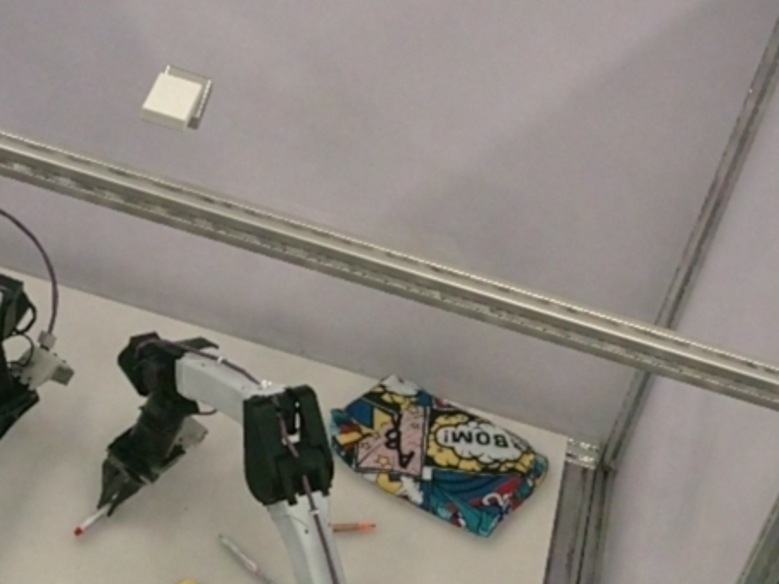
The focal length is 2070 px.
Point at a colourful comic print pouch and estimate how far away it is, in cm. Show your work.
Location: (445, 464)
Opposite edges: (342, 408), (525, 499)
Size in pixels = sqrt((525 - 342)**2 + (499 - 408)**2) = 204 px
Actual size ~ 29.7 cm
Depth = focal length * actual size / size in pixels = 2070 * 29.7 / 204 = 301.4 cm
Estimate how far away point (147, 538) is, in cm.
278.1
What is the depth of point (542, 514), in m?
3.019
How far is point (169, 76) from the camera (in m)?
1.766
